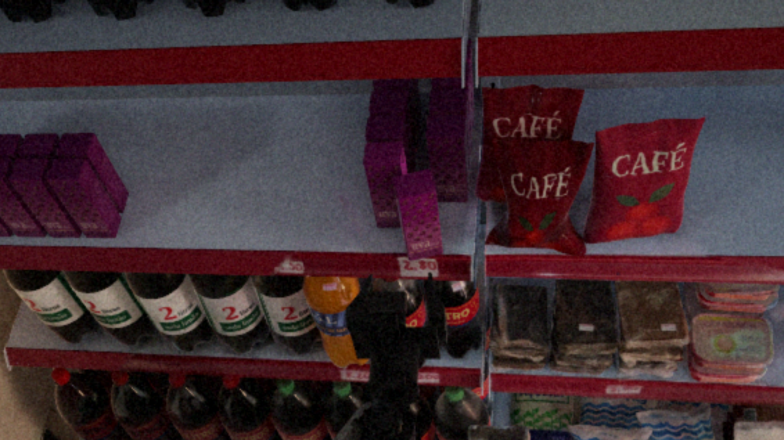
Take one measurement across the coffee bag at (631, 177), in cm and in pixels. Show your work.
Real size: about 11.3 cm
Edges: (594, 173), (686, 185)
Apparent size = sqrt((686 - 594)^2 + (185 - 173)^2) = 93 px
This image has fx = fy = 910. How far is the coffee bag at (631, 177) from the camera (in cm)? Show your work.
Distance = focal length * real size / apparent size = 910 * 11.3 / 93 = 110.6 cm
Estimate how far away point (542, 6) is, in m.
0.899
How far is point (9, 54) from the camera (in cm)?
99.4
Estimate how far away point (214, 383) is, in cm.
178.2
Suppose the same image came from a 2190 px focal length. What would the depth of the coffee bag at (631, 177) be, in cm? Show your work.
Distance = focal length * real size / apparent size = 2190 * 11.3 / 93 = 266.1 cm
